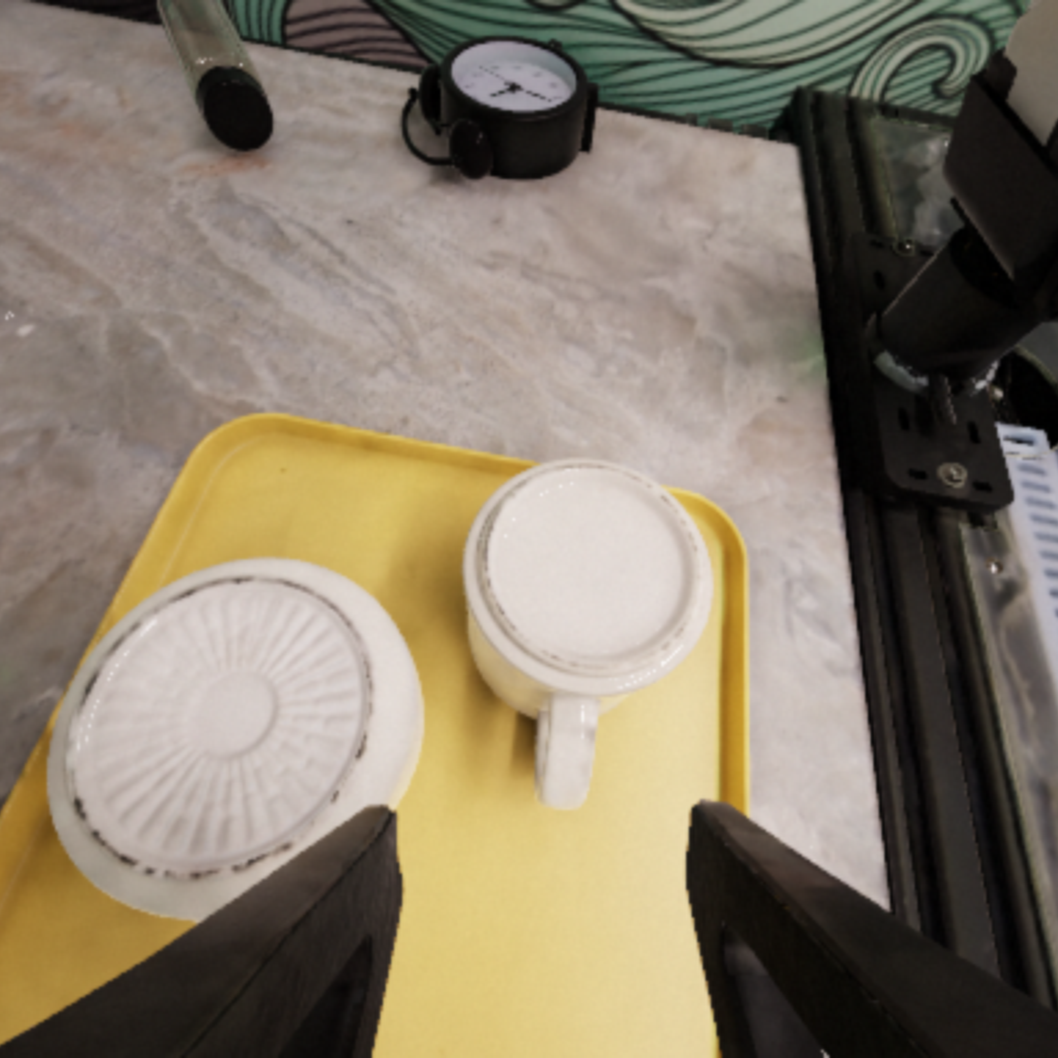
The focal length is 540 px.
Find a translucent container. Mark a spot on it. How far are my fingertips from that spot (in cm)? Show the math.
Where the fingertips would meet: pixel (540, 845), depth ≈ 7.3 cm
Translucent container: pixel (210, 28), depth ≈ 35.1 cm
Ahead = object depth - fingertip depth = 35.1 - 7.3 = 27.8 cm
Right of the fingertips ≈ -21.1 cm
Down from the fingertips ≈ -36.5 cm
Straight-line distance = sqrt(ahead^2 + right^2 + down^2) = sqrt(27.8^2 + (-21.1)^2 + (-36.5)^2) = 50.5 cm
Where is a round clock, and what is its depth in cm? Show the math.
Position in the image: (538, 130)
Edge pixels: (402, 108), (597, 108)
Span in pixels = 597 - 402 = 195 px
True span ≈ 13.8 cm
Distance = focal length * true span / span in pixels = 540 * 13.8 / 195 = 38.2 cm
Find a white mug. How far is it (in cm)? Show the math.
Position in the image: (621, 555)
Edge pixels: (464, 548), (654, 683)
Span in pixels = sqrt((654 - 464)^2 + (683 - 548)^2) = 233 px
True span ≈ 7.3 cm
Distance = focal length * true span / span in pixels = 540 * 7.3 / 233 = 16.9 cm
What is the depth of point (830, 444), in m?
0.31
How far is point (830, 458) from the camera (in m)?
0.31
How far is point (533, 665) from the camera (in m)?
0.16
